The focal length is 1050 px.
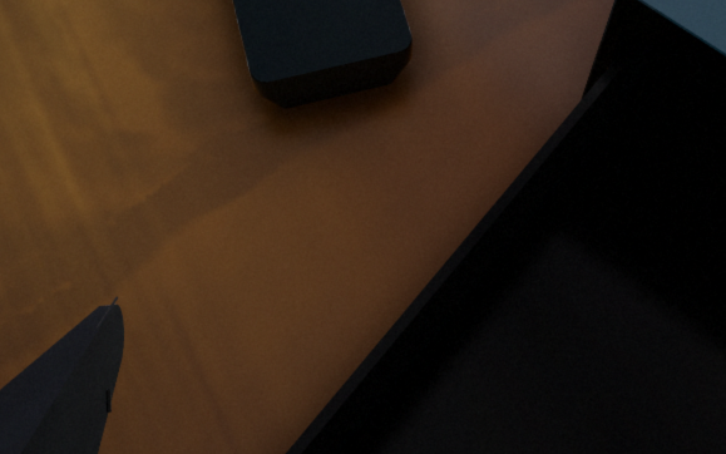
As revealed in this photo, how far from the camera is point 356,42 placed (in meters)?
0.23

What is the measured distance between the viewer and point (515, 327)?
0.22 m

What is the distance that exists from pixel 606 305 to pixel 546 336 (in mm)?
15

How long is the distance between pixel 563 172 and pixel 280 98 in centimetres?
6.6

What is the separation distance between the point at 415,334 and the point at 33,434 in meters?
0.10

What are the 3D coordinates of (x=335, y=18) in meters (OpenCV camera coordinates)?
(-0.006, -0.047, 0.234)

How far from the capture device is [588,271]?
0.22 meters

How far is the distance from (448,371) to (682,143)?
7.4cm

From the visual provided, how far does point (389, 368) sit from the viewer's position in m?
0.19

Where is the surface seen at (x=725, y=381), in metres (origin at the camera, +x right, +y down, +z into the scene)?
(0.074, 0.032, 0.214)

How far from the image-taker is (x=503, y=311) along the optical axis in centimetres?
22.0

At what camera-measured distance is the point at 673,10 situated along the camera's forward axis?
181mm

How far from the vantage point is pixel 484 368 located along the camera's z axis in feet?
0.71

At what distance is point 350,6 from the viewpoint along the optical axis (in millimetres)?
235

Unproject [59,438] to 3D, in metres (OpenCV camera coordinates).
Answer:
(-0.029, 0.020, 0.104)

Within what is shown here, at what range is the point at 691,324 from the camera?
218 mm
